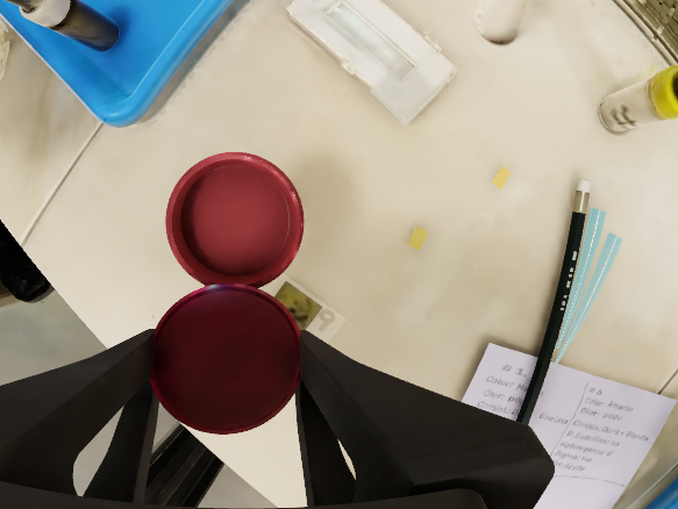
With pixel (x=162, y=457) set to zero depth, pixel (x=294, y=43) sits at -0.355 meters.
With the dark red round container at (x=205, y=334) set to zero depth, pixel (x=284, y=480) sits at 0.124 meters.
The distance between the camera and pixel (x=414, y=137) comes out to 0.203 meters.
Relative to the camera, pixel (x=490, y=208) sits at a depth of 0.205 meters.
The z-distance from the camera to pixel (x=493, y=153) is 0.201 meters.
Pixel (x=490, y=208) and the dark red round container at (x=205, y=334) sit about 0.149 meters from each other.
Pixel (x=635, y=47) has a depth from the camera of 0.187 meters.
